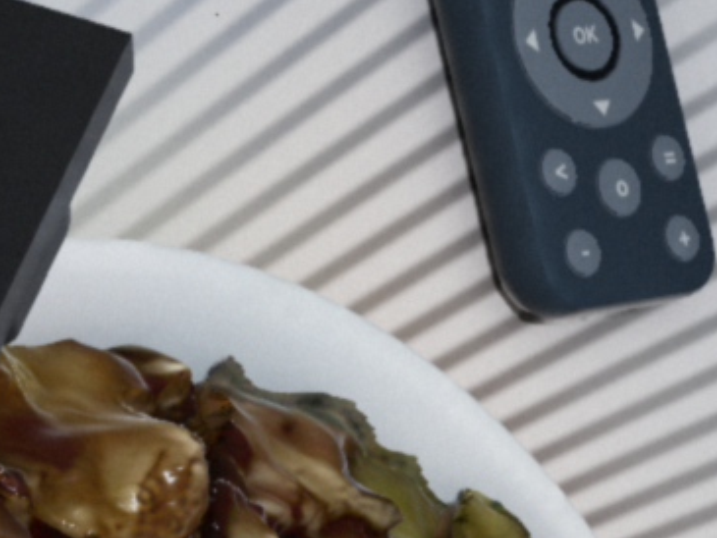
Measured from the camera, the dark remote @ [539, 156] is 24.2 inches away.
The distance from the camera to the spot at [130, 537] comes out to 18.8 inches.
The distance separating the dark remote @ [539, 156] and the spot at [130, 537] is roughly 6.1 inches.
Of the spot at [334, 415] and the spot at [329, 132], nearest the camera position is the spot at [334, 415].
The distance between the lens and the spot at [329, 16] is 24.3 inches.
